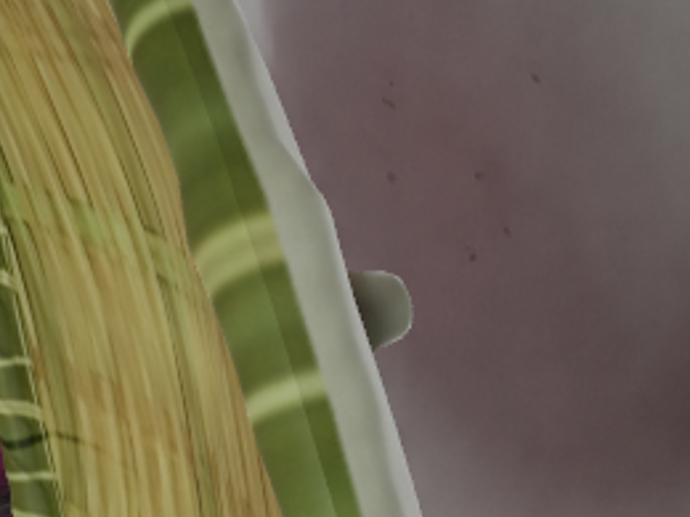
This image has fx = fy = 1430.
Tell me how far into the scene the spot at (80, 184) sits, measured from the camera. 188 millimetres.
If I'm looking through this camera, how far away is the spot at (197, 319)? 166 millimetres.
What's the distance from my viewpoint to the spot at (611, 210)? 249 millimetres.
